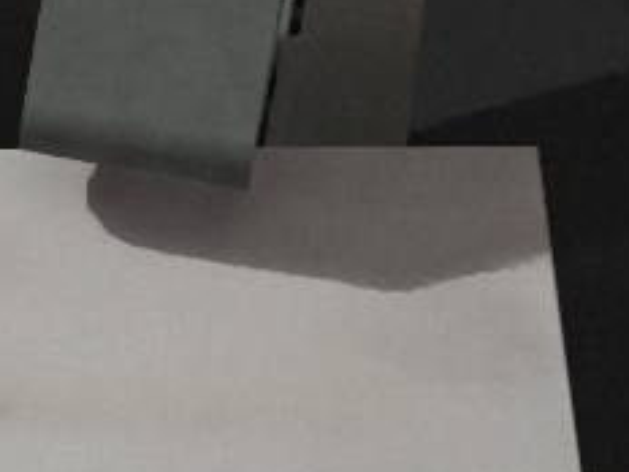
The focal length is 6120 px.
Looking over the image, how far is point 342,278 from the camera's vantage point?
905mm

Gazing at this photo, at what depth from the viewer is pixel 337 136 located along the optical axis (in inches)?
76.10

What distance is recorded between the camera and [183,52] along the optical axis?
0.887 m

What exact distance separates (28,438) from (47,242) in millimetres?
37

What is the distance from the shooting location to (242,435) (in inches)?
34.82

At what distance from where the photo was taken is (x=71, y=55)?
0.888 meters

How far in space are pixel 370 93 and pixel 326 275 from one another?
102.4 cm

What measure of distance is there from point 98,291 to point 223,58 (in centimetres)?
4.1

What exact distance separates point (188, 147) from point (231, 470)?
1.90 inches

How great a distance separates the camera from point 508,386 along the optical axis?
0.894m

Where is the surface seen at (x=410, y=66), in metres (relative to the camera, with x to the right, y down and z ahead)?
(0.030, -0.053, 1.932)

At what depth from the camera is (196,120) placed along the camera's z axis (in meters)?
0.889

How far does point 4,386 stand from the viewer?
88.6 centimetres

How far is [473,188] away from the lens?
918 mm

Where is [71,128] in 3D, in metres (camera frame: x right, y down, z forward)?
(-0.035, -0.016, 0.891)

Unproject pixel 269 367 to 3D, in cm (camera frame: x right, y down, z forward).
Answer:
(-0.7, 1.9, 89.3)

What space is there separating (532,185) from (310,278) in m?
0.039
